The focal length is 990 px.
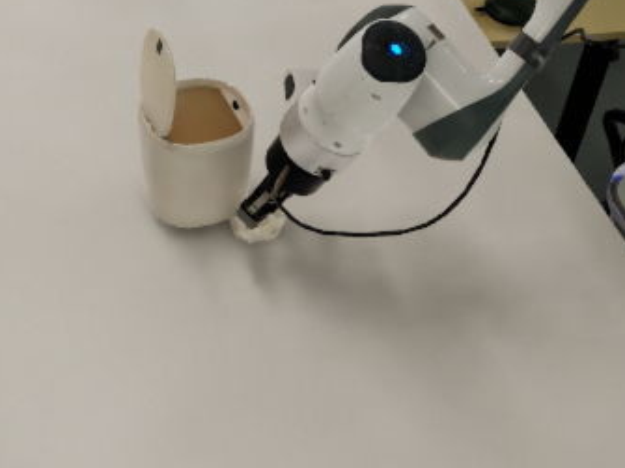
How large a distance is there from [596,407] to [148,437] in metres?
0.488

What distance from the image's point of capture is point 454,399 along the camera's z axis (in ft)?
3.571

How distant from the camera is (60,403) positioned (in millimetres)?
1042

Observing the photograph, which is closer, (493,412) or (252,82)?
(493,412)

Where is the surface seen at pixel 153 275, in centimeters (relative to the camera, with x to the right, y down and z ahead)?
(-18.8, 4.9, 118.1)

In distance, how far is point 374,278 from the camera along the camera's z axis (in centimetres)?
120.7

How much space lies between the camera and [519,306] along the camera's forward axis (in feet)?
3.921

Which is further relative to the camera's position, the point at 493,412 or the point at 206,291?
the point at 206,291

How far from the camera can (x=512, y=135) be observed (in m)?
1.433

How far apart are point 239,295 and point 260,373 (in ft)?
0.381

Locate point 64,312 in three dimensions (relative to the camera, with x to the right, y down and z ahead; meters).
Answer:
(-0.281, 0.089, 1.129)

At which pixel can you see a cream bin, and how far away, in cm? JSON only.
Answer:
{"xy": [204, 129], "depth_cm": 129.2}

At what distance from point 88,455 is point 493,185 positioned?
25.73 inches

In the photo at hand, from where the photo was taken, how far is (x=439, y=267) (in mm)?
1230

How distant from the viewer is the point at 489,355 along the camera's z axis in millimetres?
1138

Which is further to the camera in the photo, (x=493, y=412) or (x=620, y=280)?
(x=620, y=280)

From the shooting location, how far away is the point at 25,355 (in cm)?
108.2

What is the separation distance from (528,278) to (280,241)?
311 millimetres
